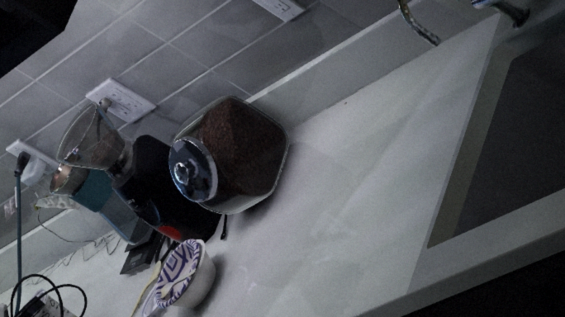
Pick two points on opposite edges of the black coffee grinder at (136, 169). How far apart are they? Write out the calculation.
True size ~ 33.2 cm
Edge pixels: (85, 133), (217, 227)
Size in pixels = sqrt((217 - 85)**2 + (227 - 133)**2) = 162 px
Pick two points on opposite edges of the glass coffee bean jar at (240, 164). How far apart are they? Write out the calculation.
True size ~ 21.2 cm
Edge pixels: (207, 104), (260, 200)
Size in pixels = sqrt((260 - 207)**2 + (200 - 104)**2) = 110 px
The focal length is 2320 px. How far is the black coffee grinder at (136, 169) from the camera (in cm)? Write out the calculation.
Depth = focal length * true size / size in pixels = 2320 * 33.2 / 162 = 475.5 cm
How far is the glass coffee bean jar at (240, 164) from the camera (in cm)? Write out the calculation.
Depth = focal length * true size / size in pixels = 2320 * 21.2 / 110 = 447.1 cm
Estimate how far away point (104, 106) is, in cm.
472.7
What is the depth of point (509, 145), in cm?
391.0
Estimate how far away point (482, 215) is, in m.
3.84
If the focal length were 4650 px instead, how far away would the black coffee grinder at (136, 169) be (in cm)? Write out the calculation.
Depth = focal length * true size / size in pixels = 4650 * 33.2 / 162 = 953.0 cm
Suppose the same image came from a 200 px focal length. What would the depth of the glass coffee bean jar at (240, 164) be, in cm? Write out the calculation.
Depth = focal length * true size / size in pixels = 200 * 21.2 / 110 = 38.5 cm
